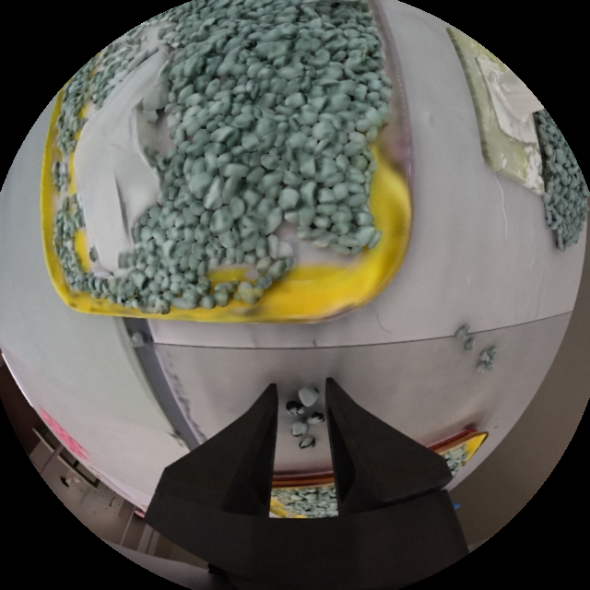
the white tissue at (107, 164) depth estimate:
54 mm
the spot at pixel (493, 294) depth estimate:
88 mm
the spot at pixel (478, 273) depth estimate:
84 mm
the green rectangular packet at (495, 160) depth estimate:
59 mm
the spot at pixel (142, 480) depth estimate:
223 mm
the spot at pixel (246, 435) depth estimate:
56 mm
